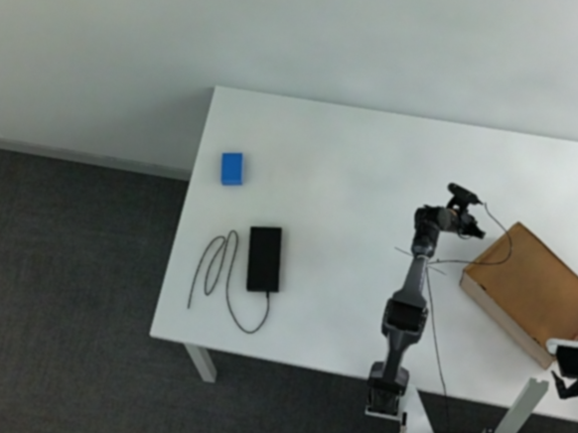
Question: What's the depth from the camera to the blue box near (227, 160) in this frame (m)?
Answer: ~2.89 m.

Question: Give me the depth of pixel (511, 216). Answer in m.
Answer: ~2.81 m.

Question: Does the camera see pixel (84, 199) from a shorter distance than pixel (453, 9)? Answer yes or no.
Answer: No.

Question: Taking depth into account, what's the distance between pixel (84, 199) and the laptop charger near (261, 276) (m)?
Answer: ~1.23 m.

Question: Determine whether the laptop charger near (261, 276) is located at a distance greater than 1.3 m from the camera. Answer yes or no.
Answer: Yes.

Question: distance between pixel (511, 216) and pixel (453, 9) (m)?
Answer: ~0.67 m.

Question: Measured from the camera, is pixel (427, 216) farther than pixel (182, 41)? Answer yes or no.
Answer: No.

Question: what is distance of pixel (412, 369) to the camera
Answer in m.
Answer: ~2.66 m.

